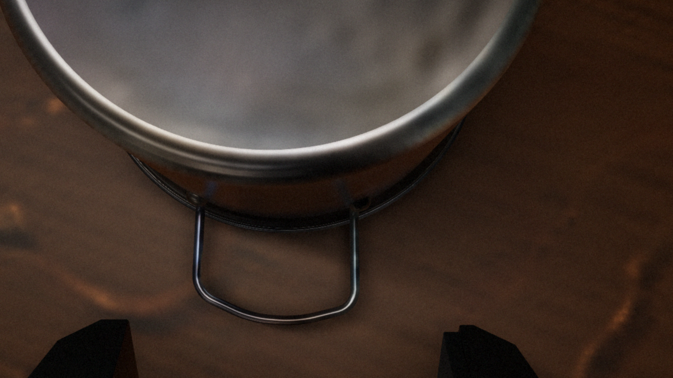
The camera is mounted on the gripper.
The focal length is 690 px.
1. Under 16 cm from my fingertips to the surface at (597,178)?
yes
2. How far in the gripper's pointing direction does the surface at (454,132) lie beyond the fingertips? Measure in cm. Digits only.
6.2
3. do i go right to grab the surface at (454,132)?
yes
